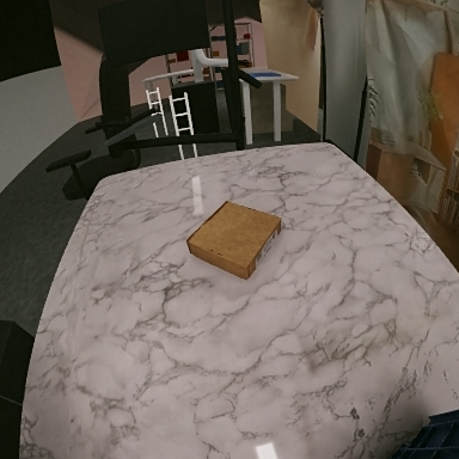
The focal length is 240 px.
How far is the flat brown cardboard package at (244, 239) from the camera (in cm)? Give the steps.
Actual size: about 10.8 cm
Opposite edges: (205, 220), (267, 251)
Size in the image = sqrt((267 - 205)^2 + (251 - 220)^2) = 69 px
Depth = focal length * actual size / size in the image = 240 * 10.8 / 69 = 37.6 cm
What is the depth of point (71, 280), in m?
0.35
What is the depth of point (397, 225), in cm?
37.7
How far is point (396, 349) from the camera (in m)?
0.22
